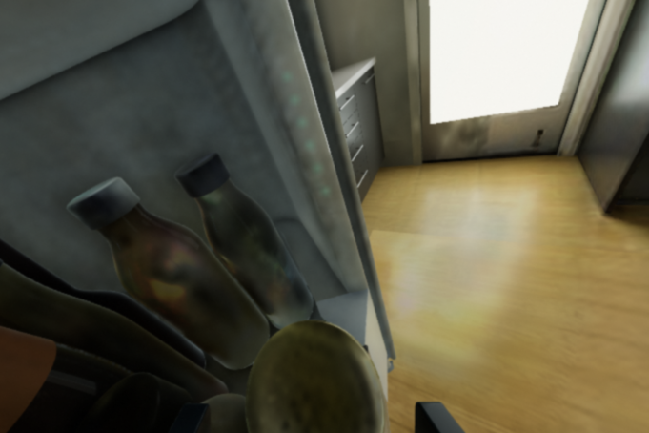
lateral/vertical alignment correction for the bottle near 170,276
Measure in inches. left 3.6 in, then up 0.8 in
how much further does the gripper need to advance to be level with the bottle near 170,276
Measure in inches. 3.5 in
How much higher or lower than the tool line is the point at 200,244, as seen by the wrist camera? Measure in inches. up 1.5 in
Is the point at 200,244 located on the left relative to the gripper in this image? yep
